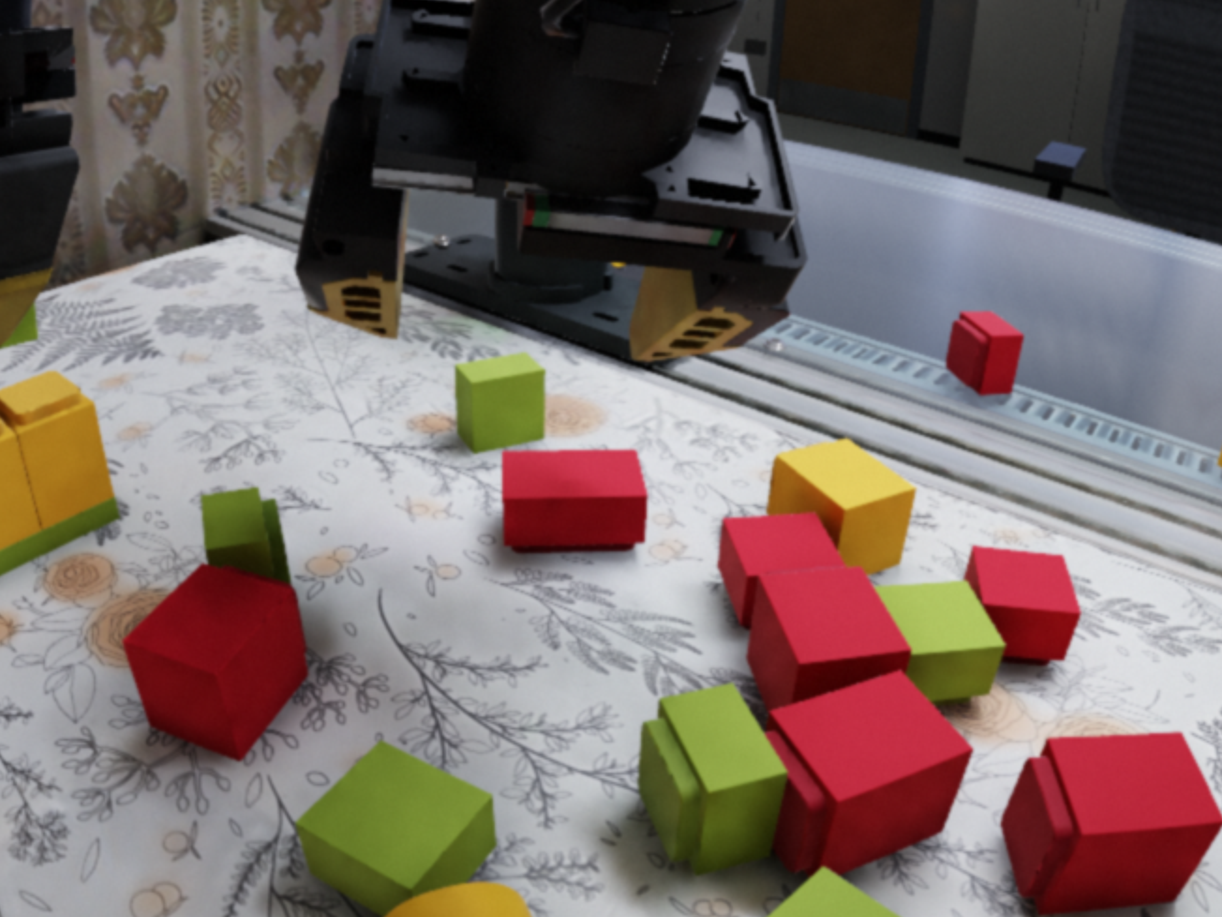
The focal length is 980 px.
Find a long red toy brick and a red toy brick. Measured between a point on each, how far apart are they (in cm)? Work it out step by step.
Long red toy brick: at (598, 512), depth: about 31.9 cm
Red toy brick: at (859, 796), depth: about 19.6 cm
Gap in the image plane: about 7.8 cm
Depth gap = 31.9 - 19.6 = 12.3 cm
Distance = sqrt(gap in the image plane^2 + depth gap^2) = sqrt(7.8^2 + 12.3^2) = 14.6 cm
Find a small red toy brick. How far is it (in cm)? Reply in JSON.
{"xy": [971, 349], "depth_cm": 45.6}
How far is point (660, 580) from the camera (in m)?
0.32
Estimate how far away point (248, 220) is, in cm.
67.5
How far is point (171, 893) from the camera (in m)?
0.18
